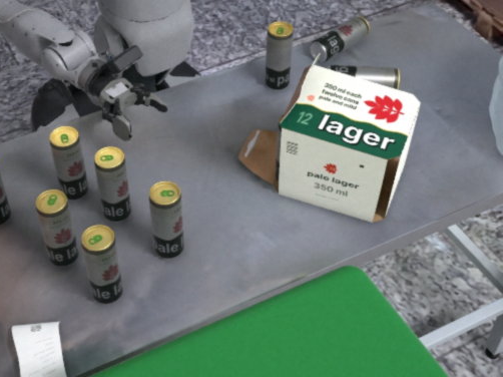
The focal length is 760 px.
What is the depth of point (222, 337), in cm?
81.3
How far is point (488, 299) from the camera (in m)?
2.305
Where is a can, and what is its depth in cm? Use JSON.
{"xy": [76, 187], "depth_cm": 149.1}
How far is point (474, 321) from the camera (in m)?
1.925
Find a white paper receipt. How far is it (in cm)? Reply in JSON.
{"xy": [33, 344], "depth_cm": 126.3}
